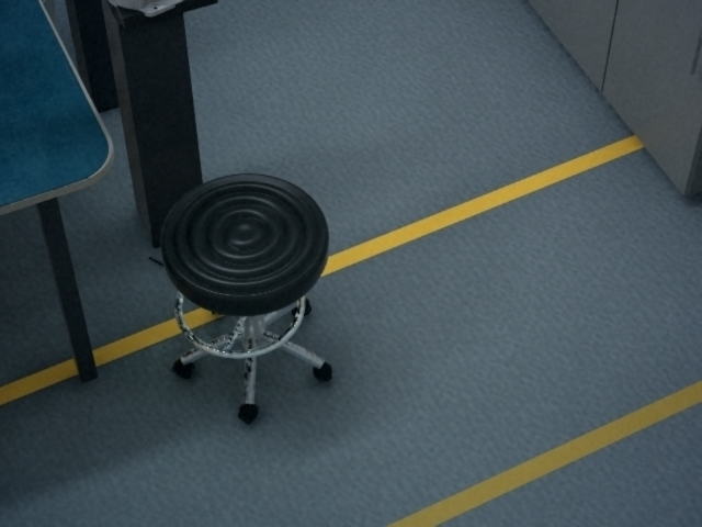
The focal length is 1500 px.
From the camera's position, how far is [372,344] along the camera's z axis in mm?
3452

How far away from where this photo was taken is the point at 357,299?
3.536m

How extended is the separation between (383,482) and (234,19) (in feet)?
5.058

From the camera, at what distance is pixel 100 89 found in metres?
3.870

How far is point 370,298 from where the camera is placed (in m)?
3.538

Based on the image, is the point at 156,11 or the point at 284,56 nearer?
the point at 156,11

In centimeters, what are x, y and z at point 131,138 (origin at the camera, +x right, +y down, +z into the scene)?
(-50.3, -28.5, 342.0)

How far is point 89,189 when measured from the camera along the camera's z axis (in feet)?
12.336

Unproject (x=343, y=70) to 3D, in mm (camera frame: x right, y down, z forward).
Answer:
(-19, -519, 4032)

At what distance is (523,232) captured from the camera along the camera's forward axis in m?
3.667

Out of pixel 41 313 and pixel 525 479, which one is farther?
pixel 41 313

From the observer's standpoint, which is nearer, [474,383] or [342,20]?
[474,383]

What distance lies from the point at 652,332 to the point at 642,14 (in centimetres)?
76.1

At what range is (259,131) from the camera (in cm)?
388.9

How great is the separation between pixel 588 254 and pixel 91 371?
3.990ft

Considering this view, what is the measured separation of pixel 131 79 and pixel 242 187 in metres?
0.338

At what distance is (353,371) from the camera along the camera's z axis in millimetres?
3403

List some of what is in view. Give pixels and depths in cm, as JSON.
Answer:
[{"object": "stool", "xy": [255, 223], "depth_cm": 309.9}]
